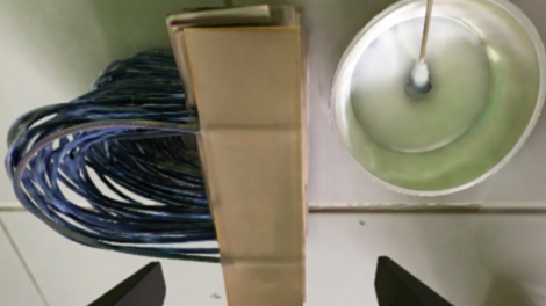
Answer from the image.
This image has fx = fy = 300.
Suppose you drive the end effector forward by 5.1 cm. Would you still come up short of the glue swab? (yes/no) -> Yes
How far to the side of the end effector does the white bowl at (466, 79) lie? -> 11.8 cm to the right
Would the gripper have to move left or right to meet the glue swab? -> Right
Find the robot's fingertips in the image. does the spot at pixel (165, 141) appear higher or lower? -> Higher
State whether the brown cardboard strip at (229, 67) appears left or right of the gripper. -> Left
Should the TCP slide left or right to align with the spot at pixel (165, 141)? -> Left
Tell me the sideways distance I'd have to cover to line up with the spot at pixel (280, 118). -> 0.4 cm to the right
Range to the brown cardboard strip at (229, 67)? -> 12.0 cm
